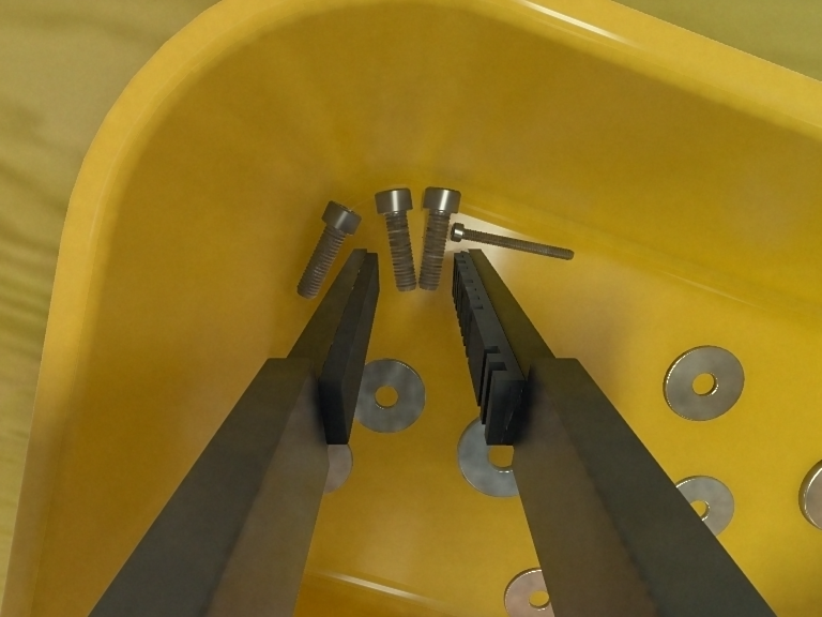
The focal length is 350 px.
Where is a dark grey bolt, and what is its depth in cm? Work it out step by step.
Pixel: (336, 220)
Edge pixels: (302, 296), (346, 207)
Size in pixels = sqrt((346 - 302)**2 + (296 - 207)**2) = 99 px
Physical size ~ 2.8 cm
Distance from the camera = focal length * physical size / size in pixels = 350 * 2.8 / 99 = 9.9 cm
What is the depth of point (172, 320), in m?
0.062
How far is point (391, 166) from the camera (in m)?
0.094
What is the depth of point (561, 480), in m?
0.035
